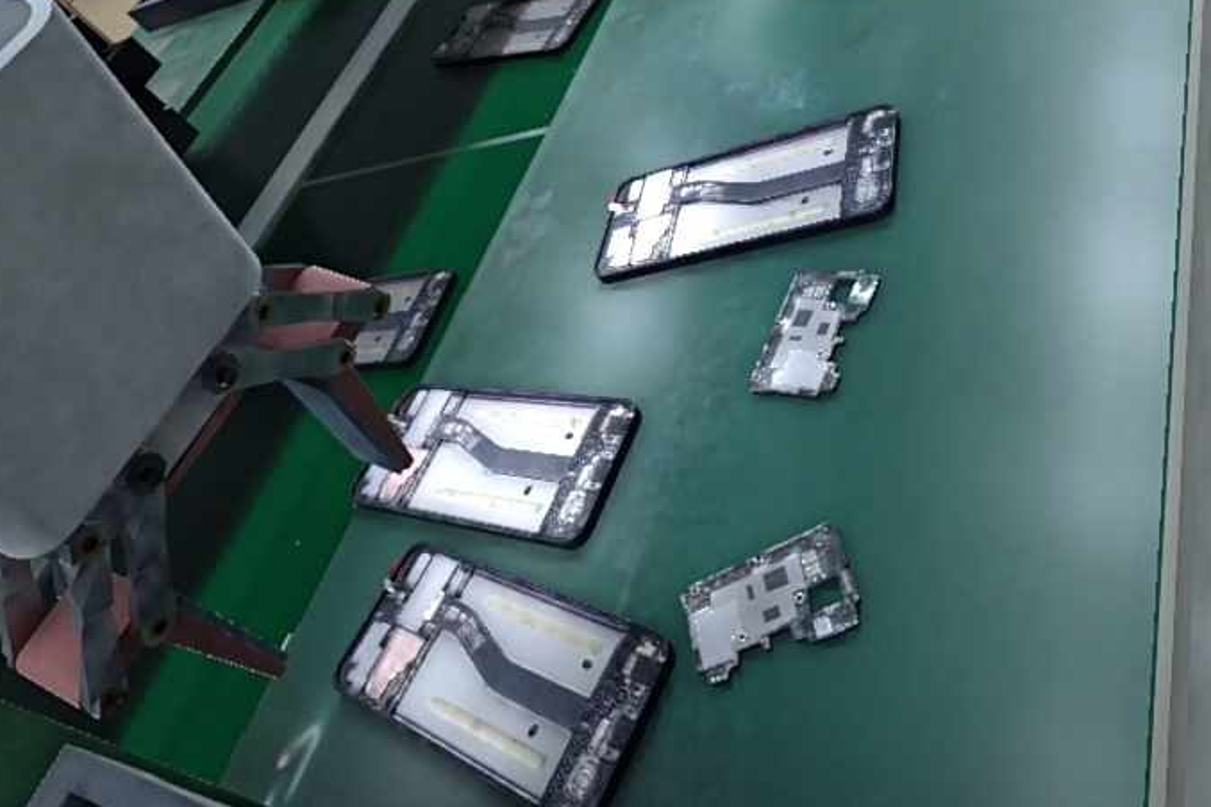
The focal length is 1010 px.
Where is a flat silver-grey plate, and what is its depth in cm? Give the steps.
Pixel: (781, 581)
Edge pixels: (691, 637), (851, 571)
Size in pixels = √((851 - 691)² + (637 - 571)²) = 173 px
True size ≈ 6.7 cm
Distance = focal length × true size / size in pixels = 1010 × 6.7 / 173 = 39.1 cm
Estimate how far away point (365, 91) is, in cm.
93.0
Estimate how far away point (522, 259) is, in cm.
60.6
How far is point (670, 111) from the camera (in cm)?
62.2
